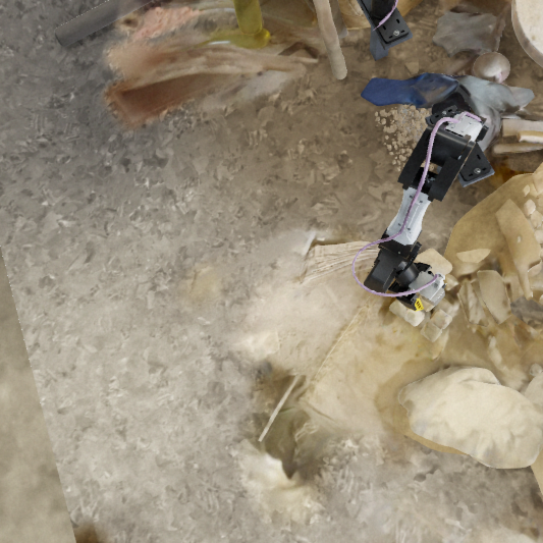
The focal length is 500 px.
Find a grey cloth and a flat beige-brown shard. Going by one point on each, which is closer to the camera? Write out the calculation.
Grey cloth: pixel (477, 92), depth ≈ 141.1 cm
Flat beige-brown shard: pixel (494, 282), depth ≈ 126.3 cm
Comparison: 126.3 < 141.1
Answer: flat beige-brown shard
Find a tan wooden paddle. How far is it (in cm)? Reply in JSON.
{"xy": [538, 137], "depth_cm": 128.9}
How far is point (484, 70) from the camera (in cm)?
142.5
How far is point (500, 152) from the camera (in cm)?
137.4
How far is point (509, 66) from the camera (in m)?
1.420
